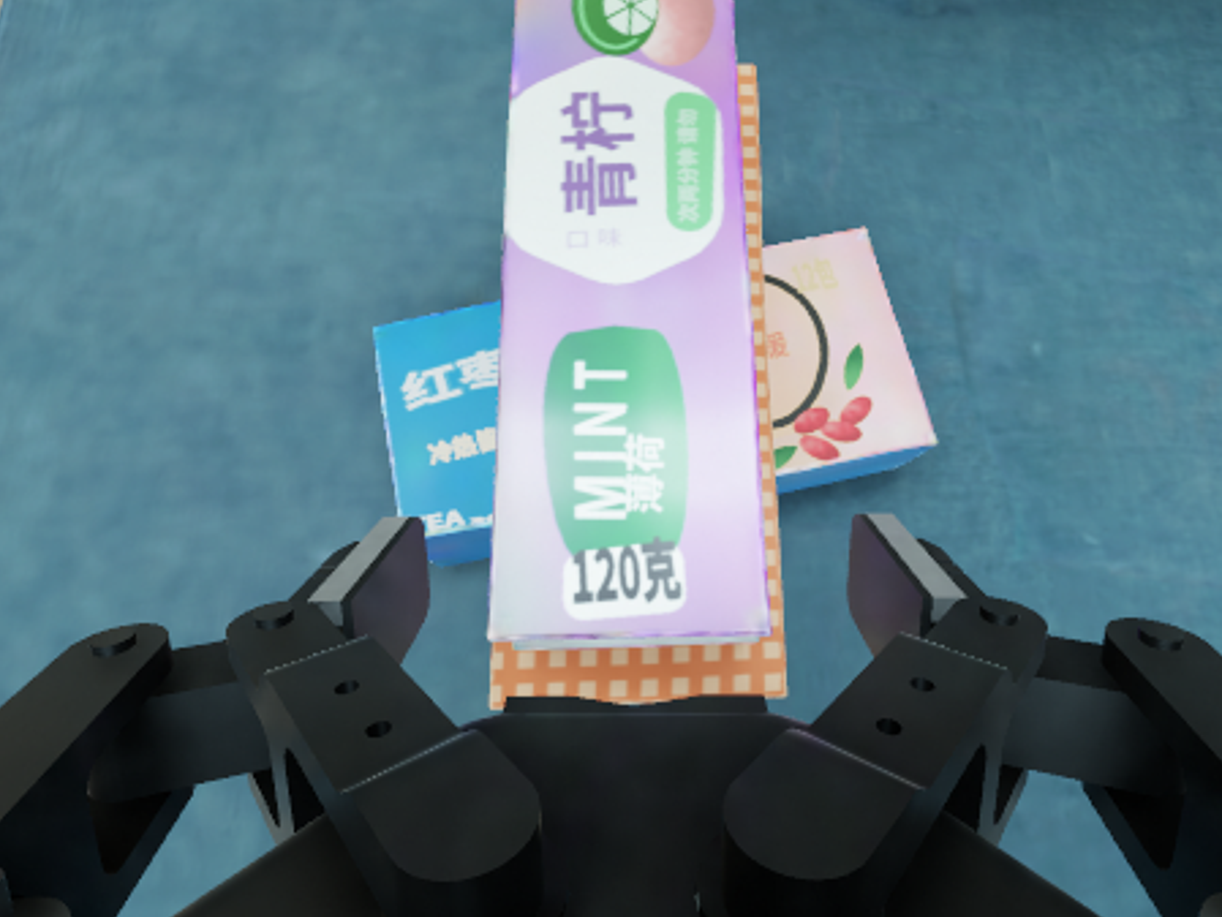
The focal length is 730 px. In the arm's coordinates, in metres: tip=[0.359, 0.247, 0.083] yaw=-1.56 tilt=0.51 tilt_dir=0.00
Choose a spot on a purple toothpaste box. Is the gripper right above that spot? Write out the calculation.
Purple toothpaste box: at (651, 47)
Spot straight below the gripper: (638, 557)
Gap right in the image ≈ 0.004 m
Gap up in the image ≈ 0.119 m
Image right, in the arm's axes = (cos(yaw), sin(yaw)) = (cos(-1.56), sin(-1.56)) = (0.011, -1.000)
Image up, in the arm's axes = (-sin(yaw), cos(yaw)) = (1.000, 0.011)
Move = gap right × image right + gap up × image up = 0.004 × (0.011, -1.000) + 0.119 × (1.000, 0.011) = (0.119, -0.003) m
New position = tip + move = (0.359, 0.247) + (0.119, -0.003) = (0.478, 0.244) m
Length of the move = √(0.119² + (-0.003)²) = 0.119 m
Lined up (within 0.02 m)? 0.119 ≥ 0.02, so no
